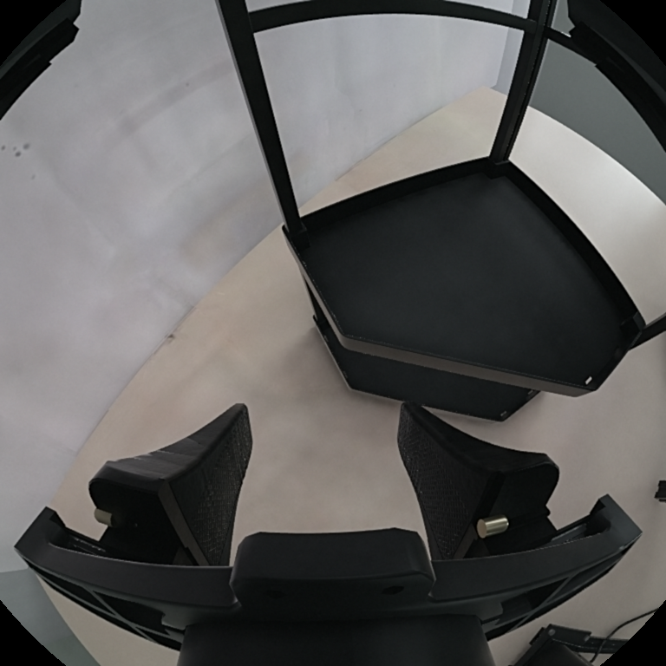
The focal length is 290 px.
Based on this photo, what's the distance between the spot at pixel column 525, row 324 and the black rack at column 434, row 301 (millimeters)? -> 68 millimetres
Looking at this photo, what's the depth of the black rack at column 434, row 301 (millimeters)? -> 184 millimetres
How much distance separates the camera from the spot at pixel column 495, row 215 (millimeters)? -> 209 millimetres
